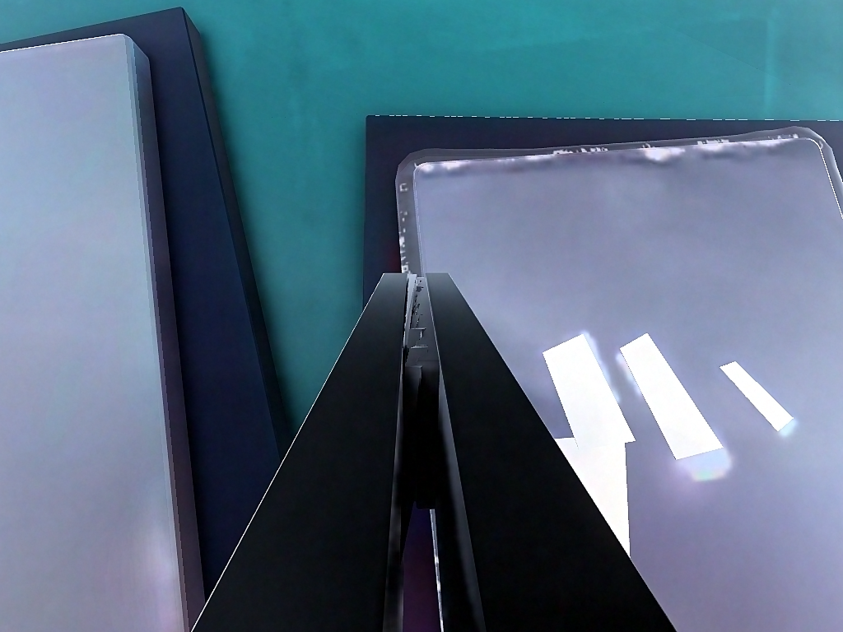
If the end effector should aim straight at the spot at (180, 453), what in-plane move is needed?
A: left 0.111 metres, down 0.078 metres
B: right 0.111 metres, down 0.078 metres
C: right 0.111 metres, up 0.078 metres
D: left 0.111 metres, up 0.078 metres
A
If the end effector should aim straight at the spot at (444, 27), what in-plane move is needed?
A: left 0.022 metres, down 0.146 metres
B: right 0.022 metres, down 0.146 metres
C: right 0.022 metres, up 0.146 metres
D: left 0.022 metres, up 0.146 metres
C
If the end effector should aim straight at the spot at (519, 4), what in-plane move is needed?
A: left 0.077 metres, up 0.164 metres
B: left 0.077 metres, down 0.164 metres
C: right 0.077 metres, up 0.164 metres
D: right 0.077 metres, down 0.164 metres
C
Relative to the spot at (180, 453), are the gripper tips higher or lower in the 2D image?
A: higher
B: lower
A
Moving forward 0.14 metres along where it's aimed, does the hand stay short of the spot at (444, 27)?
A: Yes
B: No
A
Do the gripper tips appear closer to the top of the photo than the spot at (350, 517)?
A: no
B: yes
B
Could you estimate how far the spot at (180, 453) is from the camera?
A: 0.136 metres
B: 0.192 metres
A
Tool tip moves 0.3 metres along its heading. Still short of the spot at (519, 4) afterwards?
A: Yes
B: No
B
